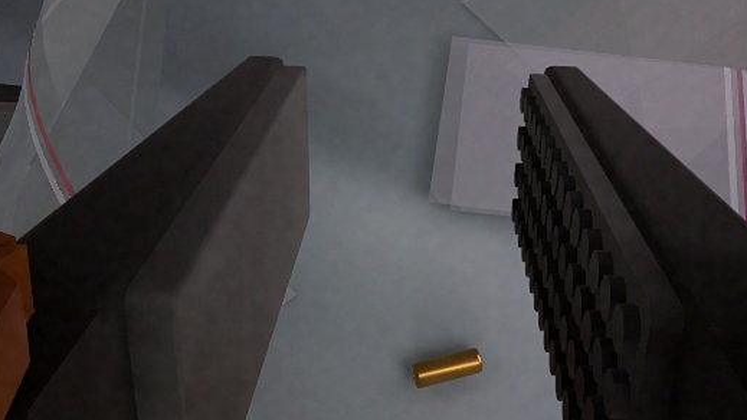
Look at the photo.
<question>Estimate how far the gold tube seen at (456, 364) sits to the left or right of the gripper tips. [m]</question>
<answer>Right: 0.011 metres.</answer>
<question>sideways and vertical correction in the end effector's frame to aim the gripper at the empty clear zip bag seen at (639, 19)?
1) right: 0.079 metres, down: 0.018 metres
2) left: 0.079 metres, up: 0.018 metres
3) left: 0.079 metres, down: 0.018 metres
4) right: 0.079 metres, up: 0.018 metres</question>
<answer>1</answer>
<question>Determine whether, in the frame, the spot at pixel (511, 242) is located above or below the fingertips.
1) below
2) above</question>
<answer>1</answer>
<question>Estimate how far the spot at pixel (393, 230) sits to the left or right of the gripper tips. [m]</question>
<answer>Left: 0.008 metres.</answer>
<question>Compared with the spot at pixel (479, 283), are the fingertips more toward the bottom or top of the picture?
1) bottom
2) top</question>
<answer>2</answer>
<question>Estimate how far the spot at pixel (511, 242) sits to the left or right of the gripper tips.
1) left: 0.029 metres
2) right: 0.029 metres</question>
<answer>2</answer>
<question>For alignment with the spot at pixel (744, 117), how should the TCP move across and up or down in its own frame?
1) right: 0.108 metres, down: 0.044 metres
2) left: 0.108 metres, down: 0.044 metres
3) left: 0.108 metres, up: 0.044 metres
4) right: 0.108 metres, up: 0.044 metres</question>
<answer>1</answer>
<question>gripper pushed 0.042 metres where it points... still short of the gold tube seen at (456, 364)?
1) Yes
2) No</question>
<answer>1</answer>
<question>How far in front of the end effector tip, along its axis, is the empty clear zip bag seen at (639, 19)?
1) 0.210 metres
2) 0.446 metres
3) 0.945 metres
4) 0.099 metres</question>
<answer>1</answer>
